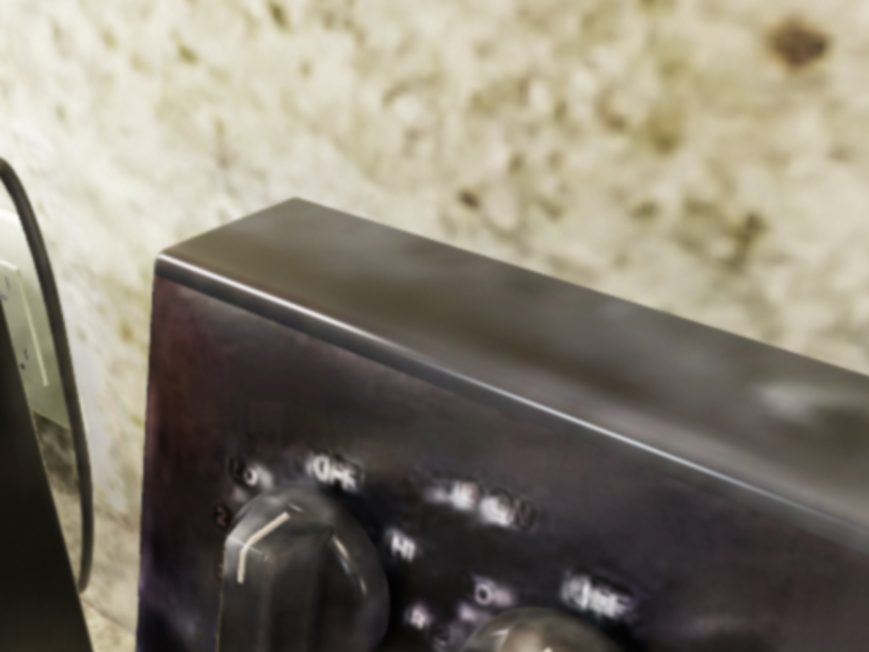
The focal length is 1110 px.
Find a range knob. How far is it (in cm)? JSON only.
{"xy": [287, 616], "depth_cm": 27.1}
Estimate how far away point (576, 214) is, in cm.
31.0
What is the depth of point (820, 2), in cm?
24.2
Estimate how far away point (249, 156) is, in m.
0.385
